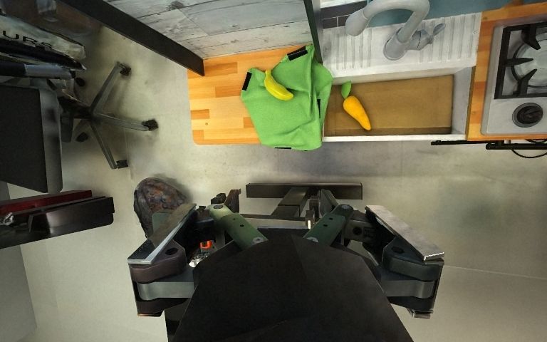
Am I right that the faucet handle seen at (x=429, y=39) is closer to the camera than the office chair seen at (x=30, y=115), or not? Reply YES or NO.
YES
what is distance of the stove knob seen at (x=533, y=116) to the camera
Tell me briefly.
Roughly 442 mm from the viewpoint.
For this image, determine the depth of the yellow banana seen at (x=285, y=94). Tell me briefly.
Looks like 563 mm.
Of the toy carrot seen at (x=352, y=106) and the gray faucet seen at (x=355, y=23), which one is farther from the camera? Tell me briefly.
It's the toy carrot.
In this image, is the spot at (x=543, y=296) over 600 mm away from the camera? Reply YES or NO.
YES
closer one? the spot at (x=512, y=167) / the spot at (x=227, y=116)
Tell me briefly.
The spot at (x=227, y=116) is nearer.
